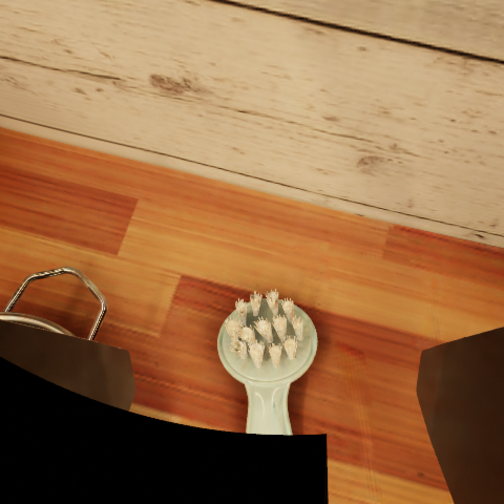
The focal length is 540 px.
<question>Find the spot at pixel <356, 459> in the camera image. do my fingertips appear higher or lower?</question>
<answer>Higher</answer>
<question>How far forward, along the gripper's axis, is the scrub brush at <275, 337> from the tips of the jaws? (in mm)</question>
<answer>87 millimeters</answer>
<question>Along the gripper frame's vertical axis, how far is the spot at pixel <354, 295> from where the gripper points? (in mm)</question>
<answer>51 millimeters down</answer>
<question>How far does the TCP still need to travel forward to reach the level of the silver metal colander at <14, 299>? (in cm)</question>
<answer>8.4 centimeters</answer>
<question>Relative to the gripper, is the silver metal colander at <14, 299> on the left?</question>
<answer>Yes</answer>
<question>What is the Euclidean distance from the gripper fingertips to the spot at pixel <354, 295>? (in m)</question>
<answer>0.126 meters</answer>
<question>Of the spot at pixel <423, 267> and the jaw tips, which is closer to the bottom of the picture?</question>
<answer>The jaw tips</answer>
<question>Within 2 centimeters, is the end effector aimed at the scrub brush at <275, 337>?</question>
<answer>No</answer>
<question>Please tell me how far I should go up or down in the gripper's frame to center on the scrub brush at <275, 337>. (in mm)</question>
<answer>56 millimeters down</answer>
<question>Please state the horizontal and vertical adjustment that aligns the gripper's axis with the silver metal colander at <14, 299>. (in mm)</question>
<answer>103 millimeters to the left, then 36 millimeters down</answer>
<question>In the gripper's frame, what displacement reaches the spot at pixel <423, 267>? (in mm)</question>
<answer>63 millimeters to the right, then 42 millimeters down, then 121 millimeters forward</answer>
